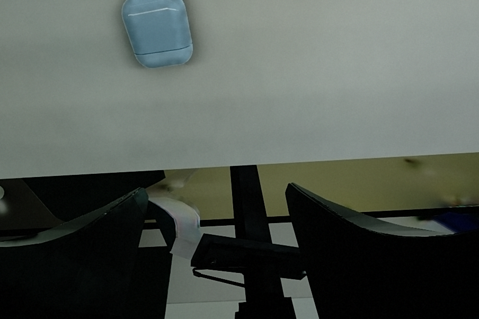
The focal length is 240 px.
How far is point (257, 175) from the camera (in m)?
0.590
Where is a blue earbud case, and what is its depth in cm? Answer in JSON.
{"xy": [154, 47], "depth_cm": 17.7}
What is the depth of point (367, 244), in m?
0.072
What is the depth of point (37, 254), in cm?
6.6
